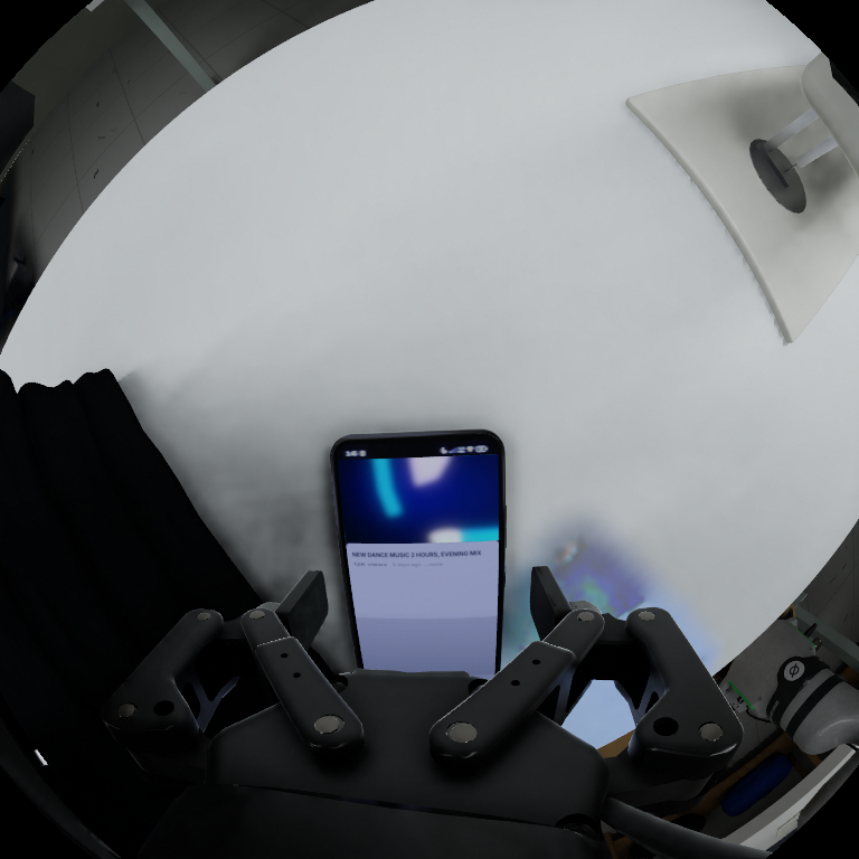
How far is the black smartphone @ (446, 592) displaced sideways from the gripper fingers? Answer in centimeters.

right by 0.8 centimeters

Relative to the hand, does point (704, 115) fall on the left or right?
[A] right [B] left

A

Tell me whether point (711, 128) or point (494, 579) is closer to the end effector's fingertips.
[A] point (711, 128) [B] point (494, 579)

B

What's the remaining forward stroke to the black smartphone? Answer in centimeters.

0.7 centimeters

you need to point at point (704, 115) - up or down in your camera picture?
[A] up [B] down

A

